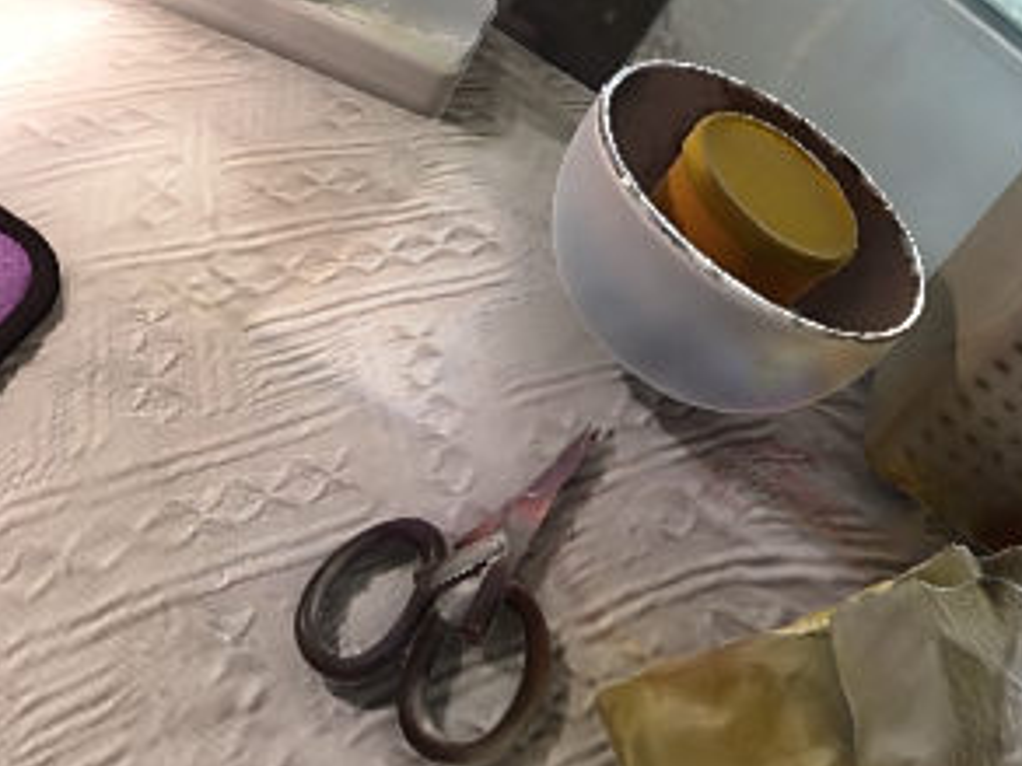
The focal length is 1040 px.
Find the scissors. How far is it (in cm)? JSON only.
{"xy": [467, 613], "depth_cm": 24.0}
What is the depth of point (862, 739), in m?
0.206
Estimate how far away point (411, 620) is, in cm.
23.2
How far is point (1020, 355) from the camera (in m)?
0.284
